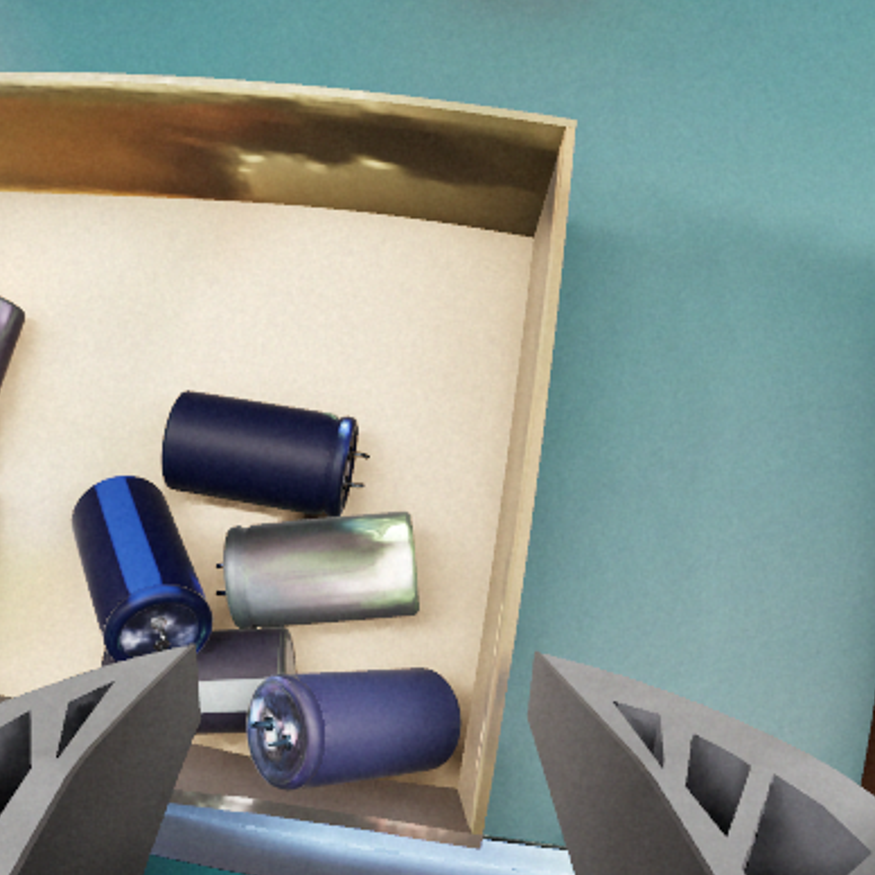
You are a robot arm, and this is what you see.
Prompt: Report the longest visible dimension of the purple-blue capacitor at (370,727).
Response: about 6.9cm

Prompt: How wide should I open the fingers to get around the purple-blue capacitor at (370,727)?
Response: about 3.4cm

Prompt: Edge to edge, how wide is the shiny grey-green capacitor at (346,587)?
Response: about 3.5cm

